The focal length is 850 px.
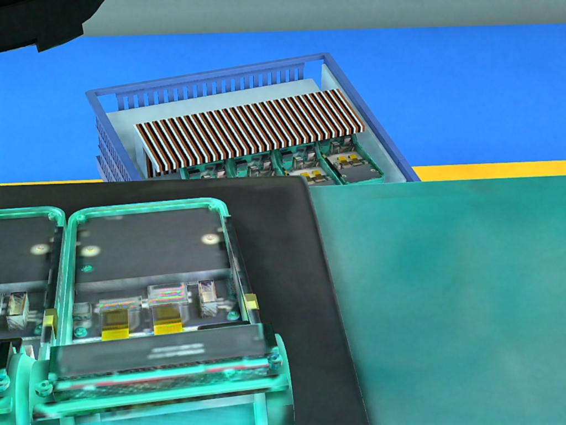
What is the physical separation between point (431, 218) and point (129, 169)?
3.175 feet

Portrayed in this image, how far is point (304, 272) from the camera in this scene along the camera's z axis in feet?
1.279

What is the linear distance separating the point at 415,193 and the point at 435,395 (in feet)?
0.494

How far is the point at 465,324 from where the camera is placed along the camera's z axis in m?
0.370

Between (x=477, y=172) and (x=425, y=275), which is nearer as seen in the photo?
(x=425, y=275)

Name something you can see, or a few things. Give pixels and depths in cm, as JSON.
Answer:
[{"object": "blue crate", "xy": [186, 139], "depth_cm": 138.3}]

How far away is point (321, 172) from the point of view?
1419 mm

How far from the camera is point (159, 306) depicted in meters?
0.350

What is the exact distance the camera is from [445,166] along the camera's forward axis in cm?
204.8

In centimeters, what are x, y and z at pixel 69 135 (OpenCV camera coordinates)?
(-54.1, -19.4, 216.4)

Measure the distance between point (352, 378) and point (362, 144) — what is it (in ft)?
4.021

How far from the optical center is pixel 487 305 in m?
0.382

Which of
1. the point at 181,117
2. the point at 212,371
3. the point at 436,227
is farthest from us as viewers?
the point at 181,117

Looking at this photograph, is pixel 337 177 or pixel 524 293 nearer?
pixel 524 293

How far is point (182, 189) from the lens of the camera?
0.450 meters

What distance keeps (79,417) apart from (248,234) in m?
0.155

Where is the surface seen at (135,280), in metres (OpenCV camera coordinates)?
(-0.062, 0.029, 0.360)

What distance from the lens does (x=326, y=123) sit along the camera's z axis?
1434 mm
